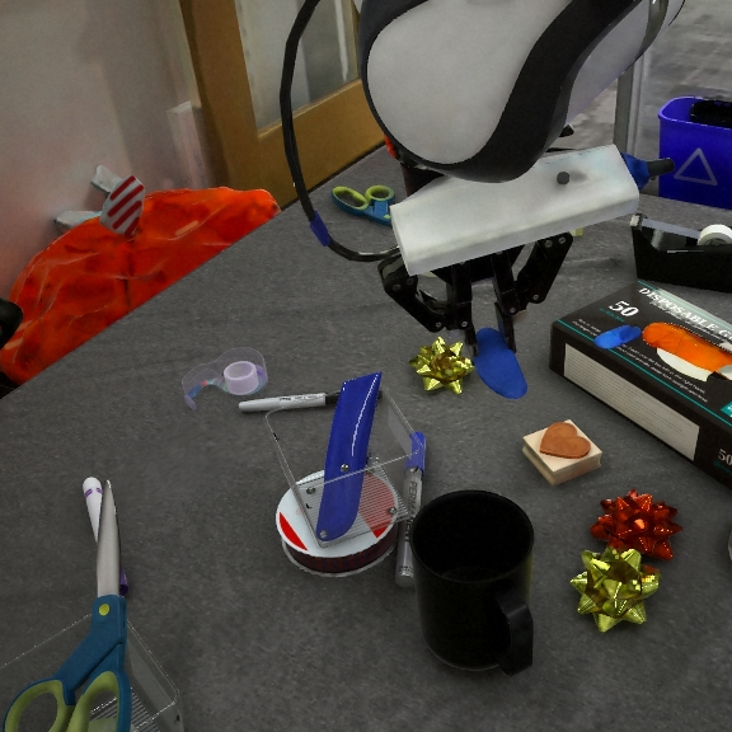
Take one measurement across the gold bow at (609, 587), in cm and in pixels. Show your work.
Real size ≈ 6.3 cm
Edges: (580, 594), (660, 576)
Size in pixels = √((660 − 580)² + (594 − 576)²) = 82 px
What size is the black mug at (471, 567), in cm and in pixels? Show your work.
Real size ≈ 12.3 cm
Edges: (471, 489), (471, 670)
Size in pixels = 670 − 489 = 181 px
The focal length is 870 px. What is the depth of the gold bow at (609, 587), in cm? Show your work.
Depth = focal length × real size / size in pixels = 870 × 6.3 / 82 = 66.8 cm
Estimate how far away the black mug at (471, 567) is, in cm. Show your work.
Depth = focal length × real size / size in pixels = 870 × 12.3 / 181 = 59.1 cm
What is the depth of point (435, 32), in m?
0.331
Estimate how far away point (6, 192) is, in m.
2.138
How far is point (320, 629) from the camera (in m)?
0.643
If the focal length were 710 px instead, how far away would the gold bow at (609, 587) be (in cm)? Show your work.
Depth = focal length × real size / size in pixels = 710 × 6.3 / 82 = 54.5 cm
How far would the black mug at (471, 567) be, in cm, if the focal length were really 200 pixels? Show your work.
Depth = focal length × real size / size in pixels = 200 × 12.3 / 181 = 13.6 cm
